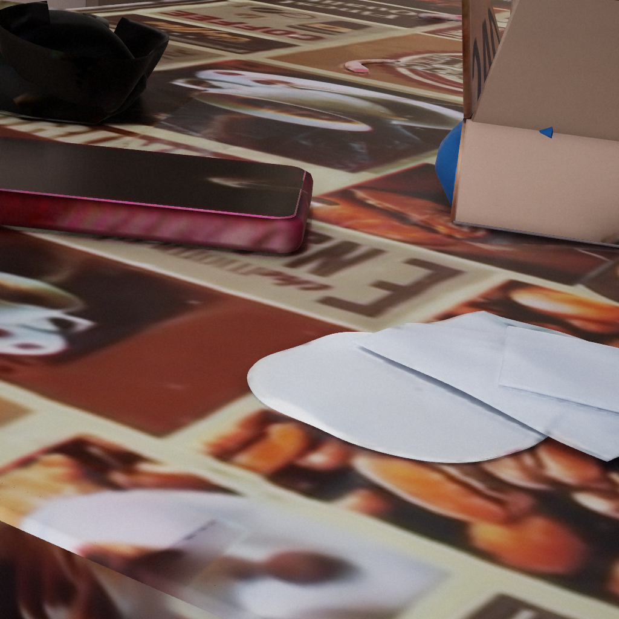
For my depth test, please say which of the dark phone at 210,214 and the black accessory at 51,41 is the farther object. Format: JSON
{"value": "black accessory"}
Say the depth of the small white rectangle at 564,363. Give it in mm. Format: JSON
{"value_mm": 350}
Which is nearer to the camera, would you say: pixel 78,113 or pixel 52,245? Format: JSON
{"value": "pixel 52,245"}
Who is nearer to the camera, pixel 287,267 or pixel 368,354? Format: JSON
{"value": "pixel 368,354"}
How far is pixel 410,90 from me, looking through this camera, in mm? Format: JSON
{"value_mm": 735}
